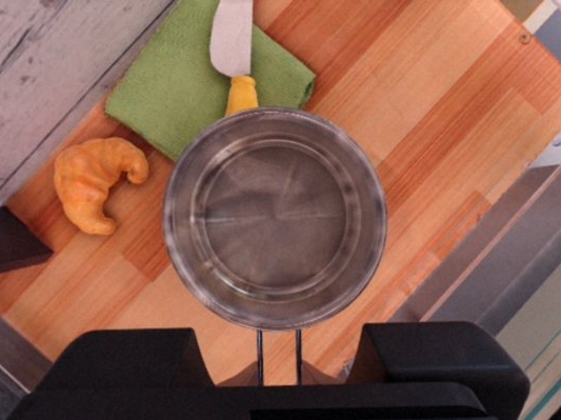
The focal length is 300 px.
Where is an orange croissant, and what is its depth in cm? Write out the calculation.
Position in the image: (83, 179)
Edge pixels: (69, 219), (120, 138)
Size in pixels = √((120 - 69)² + (219 - 138)²) = 96 px
Real size ≈ 6.0 cm
Distance from the camera = focal length · real size / size in pixels = 300 · 6.0 / 96 = 18.8 cm
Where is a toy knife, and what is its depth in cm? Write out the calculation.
Position in the image: (223, 54)
Edge pixels: (210, 58), (250, 56)
Size in pixels = √((250 - 210)² + (58 - 56)²) = 40 px
Real size ≈ 2.5 cm
Distance from the camera = focal length · real size / size in pixels = 300 · 2.5 / 40 = 18.8 cm
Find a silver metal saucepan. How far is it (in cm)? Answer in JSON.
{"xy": [297, 196], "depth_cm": 15.9}
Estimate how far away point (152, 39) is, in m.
0.19
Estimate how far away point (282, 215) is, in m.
0.16
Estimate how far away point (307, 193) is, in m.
0.16
